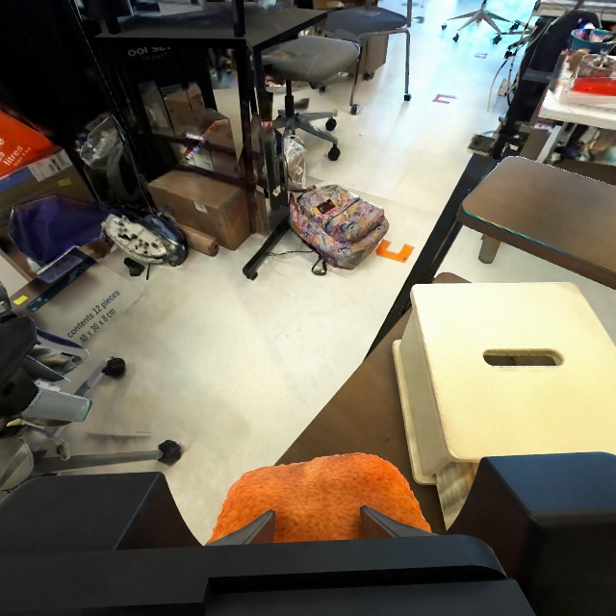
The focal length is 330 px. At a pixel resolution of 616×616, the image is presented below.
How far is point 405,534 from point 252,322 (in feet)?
4.071

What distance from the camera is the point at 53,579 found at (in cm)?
3.1

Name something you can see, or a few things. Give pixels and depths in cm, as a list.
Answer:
- office chair [284, 62]: 163.3 cm

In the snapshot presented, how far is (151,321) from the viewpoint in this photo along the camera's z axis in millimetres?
1326

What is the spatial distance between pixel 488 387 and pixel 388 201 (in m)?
1.671

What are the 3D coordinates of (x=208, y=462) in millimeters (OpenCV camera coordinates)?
(-300, 465, 991)

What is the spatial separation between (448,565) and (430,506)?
31.7cm

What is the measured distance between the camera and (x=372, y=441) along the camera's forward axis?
32.8 cm

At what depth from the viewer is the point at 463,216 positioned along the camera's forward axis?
34.5cm

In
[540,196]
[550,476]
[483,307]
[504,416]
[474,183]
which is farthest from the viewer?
[474,183]

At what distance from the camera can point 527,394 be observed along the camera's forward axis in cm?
23.9

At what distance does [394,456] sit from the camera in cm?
31.8

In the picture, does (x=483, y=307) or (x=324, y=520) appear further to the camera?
(x=483, y=307)

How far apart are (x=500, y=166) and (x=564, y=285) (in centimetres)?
17.6

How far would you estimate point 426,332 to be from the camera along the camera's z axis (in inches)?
10.69

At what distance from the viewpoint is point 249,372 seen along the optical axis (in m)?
1.172

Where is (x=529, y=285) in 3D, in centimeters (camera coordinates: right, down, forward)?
(20.1, -2.0, 29.8)

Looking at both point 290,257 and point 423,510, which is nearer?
point 423,510
